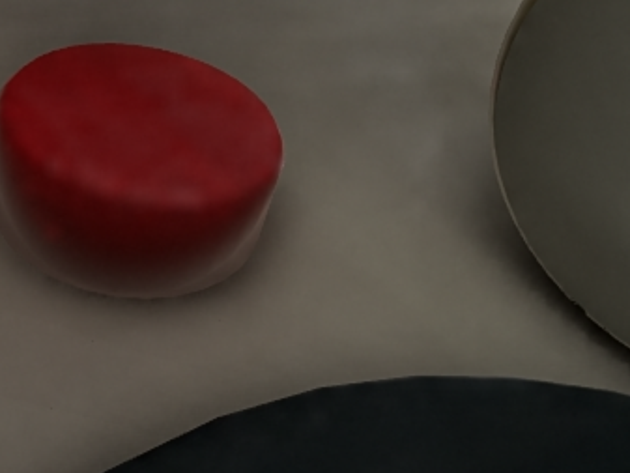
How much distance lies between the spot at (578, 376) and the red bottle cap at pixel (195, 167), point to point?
Around 54 millimetres.
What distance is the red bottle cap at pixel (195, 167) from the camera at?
Around 71 millimetres.
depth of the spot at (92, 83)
Around 77 millimetres.
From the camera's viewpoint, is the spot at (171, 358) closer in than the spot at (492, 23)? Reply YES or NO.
YES.
